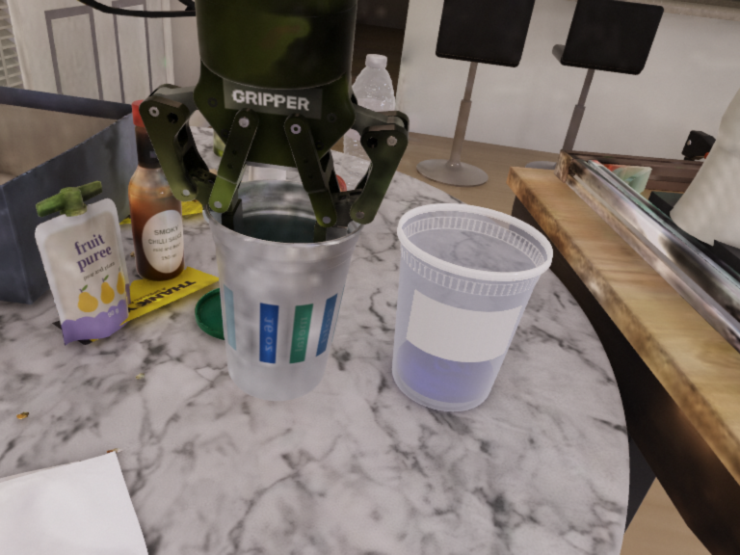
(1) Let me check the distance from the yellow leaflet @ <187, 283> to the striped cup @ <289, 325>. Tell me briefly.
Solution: Around 0.276 m.
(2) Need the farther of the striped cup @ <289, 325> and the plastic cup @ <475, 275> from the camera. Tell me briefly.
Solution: The plastic cup is deeper.
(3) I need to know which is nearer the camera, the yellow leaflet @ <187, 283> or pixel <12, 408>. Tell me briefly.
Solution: Pixel <12, 408> is closer to the camera.
